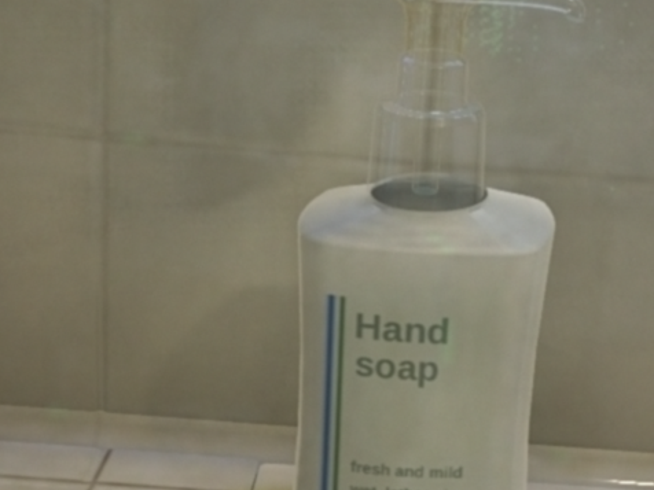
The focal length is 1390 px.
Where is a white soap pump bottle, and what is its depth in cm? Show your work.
Position in the image: (422, 460)
Opposite edges: (301, 325), (536, 338)
Size in the image = √((536 − 301)² + (338 − 325)²) = 235 px
True size ≈ 6.4 cm
Depth = focal length × true size ÷ size in the image = 1390 × 6.4 ÷ 235 = 37.9 cm
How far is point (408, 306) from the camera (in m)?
0.367
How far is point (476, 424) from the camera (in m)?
0.377
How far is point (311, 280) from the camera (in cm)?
37.2
